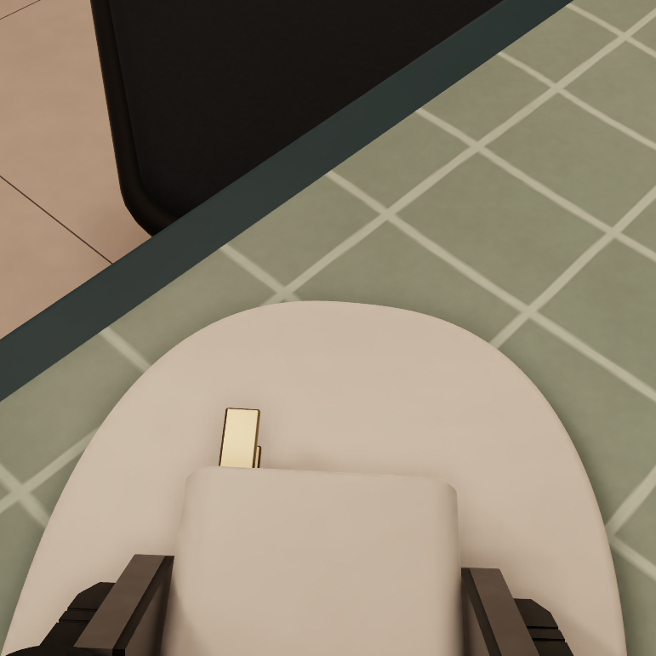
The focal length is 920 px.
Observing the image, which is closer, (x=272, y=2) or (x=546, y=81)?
(x=546, y=81)

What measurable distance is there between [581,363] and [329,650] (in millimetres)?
110

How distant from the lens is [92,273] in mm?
1199

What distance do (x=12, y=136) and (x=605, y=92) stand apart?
1.227m

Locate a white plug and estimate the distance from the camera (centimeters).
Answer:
(292, 578), 14.0 centimeters

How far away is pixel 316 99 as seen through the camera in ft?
2.323

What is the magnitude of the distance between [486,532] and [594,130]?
14.4 cm

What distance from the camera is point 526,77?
287 mm

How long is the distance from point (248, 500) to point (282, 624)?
0.069ft

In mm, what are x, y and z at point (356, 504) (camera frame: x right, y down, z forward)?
(5, 29, 149)

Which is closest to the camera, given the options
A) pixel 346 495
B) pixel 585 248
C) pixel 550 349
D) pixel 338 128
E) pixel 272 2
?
pixel 346 495

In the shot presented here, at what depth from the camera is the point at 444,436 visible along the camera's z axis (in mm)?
192

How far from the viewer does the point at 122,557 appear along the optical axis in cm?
17.4

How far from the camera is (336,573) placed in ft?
0.463

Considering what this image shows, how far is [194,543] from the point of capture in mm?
144

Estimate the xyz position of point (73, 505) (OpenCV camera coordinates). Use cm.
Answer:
(-5.0, 3.5, 18.1)

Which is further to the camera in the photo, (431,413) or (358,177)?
(358,177)

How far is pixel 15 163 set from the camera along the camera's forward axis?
132.7 cm
